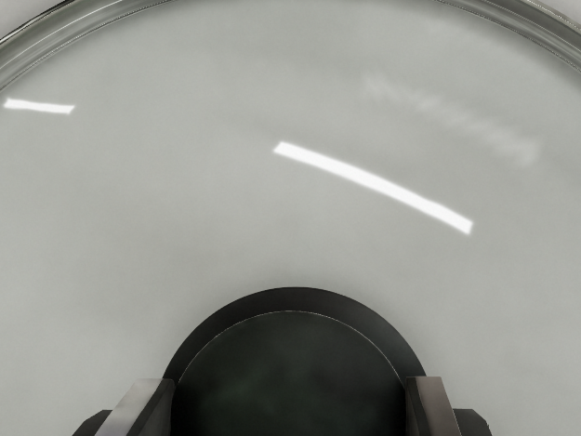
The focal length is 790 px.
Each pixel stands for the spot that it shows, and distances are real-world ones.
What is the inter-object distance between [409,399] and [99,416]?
0.175ft

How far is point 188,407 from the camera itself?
0.466 ft

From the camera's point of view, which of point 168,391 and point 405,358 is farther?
point 405,358

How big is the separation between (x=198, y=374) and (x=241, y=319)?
0.081 ft

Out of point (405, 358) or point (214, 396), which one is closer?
point (214, 396)

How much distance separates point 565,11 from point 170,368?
0.14 metres

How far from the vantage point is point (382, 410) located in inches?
5.51

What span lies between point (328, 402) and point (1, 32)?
14.5 cm

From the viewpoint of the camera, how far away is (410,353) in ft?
0.54

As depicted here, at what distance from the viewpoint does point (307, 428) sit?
137 millimetres

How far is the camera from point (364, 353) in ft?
0.47

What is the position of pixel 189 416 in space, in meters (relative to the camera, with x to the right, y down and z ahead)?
(-0.018, 0.035, 0.142)

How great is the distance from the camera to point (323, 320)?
14.6cm

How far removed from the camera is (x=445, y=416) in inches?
4.90

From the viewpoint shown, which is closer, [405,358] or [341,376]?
[341,376]

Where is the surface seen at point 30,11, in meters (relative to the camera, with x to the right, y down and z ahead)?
(-0.071, -0.057, 0.222)

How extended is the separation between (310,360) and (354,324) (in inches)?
1.02

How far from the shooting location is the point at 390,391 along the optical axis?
0.14m

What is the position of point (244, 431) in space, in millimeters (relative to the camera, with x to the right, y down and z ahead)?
(-8, 37, 138)

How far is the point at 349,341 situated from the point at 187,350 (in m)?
0.04

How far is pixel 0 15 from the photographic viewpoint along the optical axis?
0.22 m
